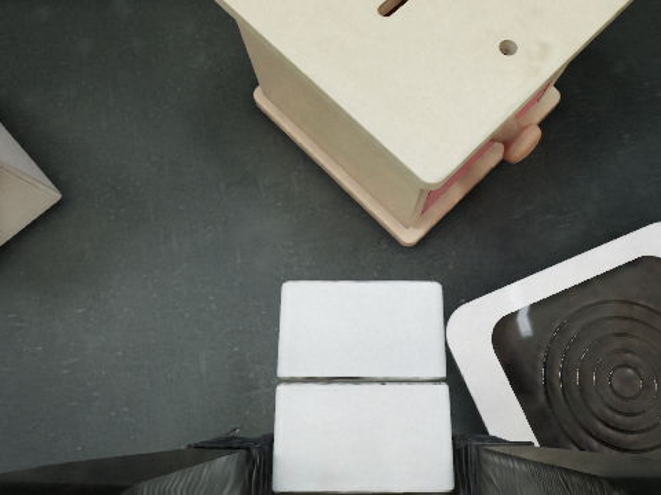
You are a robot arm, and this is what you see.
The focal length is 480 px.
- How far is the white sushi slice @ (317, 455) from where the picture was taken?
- 3.8 inches
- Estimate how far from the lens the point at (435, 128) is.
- 7.9 inches
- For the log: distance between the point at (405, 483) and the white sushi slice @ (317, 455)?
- 0.7 inches
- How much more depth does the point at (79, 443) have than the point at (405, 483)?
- 7.4 inches
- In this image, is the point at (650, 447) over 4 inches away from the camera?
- Yes
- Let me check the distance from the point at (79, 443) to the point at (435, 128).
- 10.3 inches
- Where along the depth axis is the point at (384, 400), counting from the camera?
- 3.9 inches
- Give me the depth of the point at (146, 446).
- 11.0 inches
